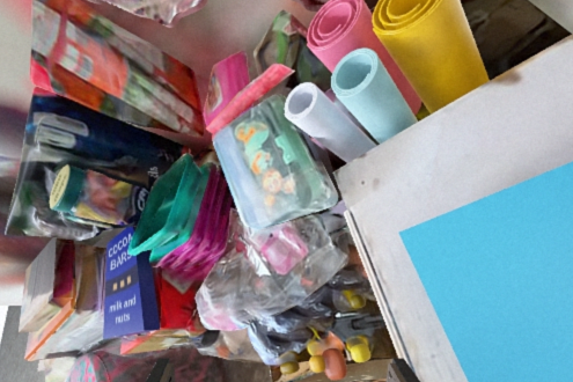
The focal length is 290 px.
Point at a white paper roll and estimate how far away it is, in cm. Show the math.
Position in the image: (338, 126)
Edges: (315, 138), (341, 110)
Apparent size = sqrt((341 - 315)^2 + (138 - 110)^2) = 38 px
Actual size ≈ 4.0 cm
Depth = focal length * actual size / apparent size = 290 * 4.0 / 38 = 30.5 cm
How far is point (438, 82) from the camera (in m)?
0.296
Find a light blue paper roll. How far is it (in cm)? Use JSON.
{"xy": [365, 85], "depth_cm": 25.2}
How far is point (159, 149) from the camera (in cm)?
63.0
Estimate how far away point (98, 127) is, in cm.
54.3
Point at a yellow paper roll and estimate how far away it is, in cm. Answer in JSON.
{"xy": [430, 35], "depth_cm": 25.2}
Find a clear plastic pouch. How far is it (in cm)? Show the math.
Position in the image: (283, 155)
Edges: (246, 86), (292, 219)
Apparent size = sqrt((292 - 246)^2 + (219 - 86)^2) = 141 px
Actual size ≈ 17.1 cm
Depth = focal length * actual size / apparent size = 290 * 17.1 / 141 = 35.2 cm
